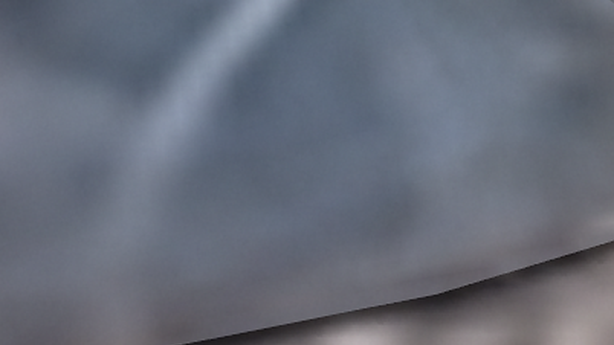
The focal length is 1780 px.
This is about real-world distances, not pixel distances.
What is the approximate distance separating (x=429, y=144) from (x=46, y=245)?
0.161ft

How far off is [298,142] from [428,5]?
2.7cm

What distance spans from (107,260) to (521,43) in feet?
0.204

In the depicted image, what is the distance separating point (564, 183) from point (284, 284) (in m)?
0.038

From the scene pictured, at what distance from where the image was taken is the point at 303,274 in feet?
0.708

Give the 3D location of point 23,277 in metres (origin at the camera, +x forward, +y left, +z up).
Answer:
(0.211, 0.033, -0.012)

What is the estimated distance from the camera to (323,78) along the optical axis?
229mm

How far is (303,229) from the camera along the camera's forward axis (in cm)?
21.8

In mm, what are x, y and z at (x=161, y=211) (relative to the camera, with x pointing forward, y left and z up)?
(217, 18, -5)

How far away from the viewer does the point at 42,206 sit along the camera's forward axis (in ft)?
0.708

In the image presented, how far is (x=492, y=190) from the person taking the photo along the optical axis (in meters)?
0.223

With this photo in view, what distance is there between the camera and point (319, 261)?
21.7cm

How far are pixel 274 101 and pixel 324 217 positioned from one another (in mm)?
18

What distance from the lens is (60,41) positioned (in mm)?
228

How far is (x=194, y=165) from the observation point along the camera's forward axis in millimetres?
221

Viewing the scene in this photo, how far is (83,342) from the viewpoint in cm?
20.8

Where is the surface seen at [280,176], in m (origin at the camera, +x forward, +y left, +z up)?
(0.221, 0.003, 0.000)
